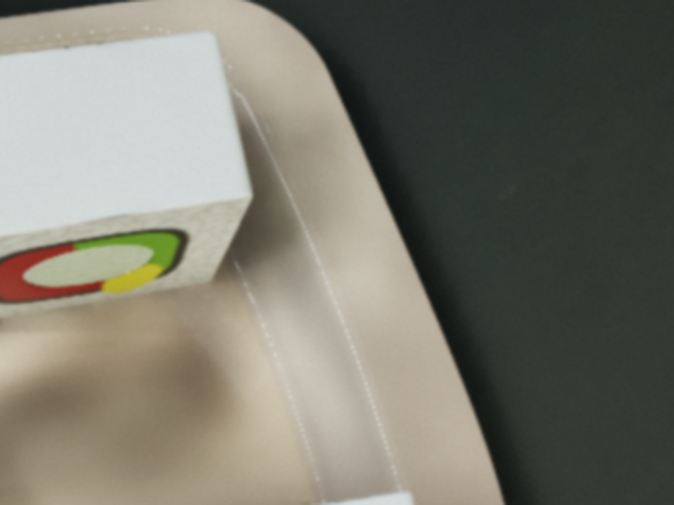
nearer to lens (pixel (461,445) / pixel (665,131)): pixel (461,445)
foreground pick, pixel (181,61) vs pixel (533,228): pixel (181,61)
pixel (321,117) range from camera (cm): 18.6
